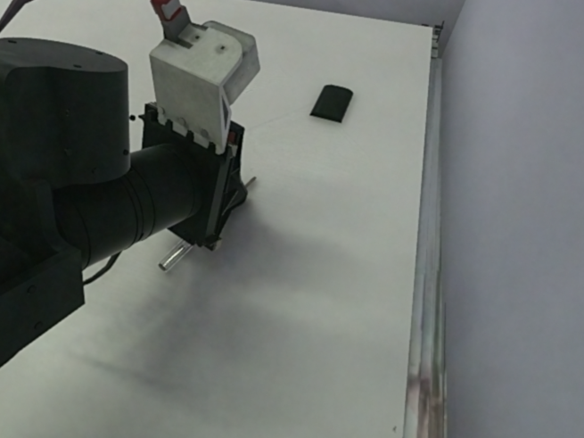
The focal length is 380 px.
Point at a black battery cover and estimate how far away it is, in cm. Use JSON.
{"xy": [333, 109], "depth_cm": 46.0}
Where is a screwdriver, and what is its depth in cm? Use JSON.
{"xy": [168, 258], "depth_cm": 32.9}
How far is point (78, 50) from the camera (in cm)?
18.8
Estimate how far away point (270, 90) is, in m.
0.496
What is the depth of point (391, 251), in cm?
34.9
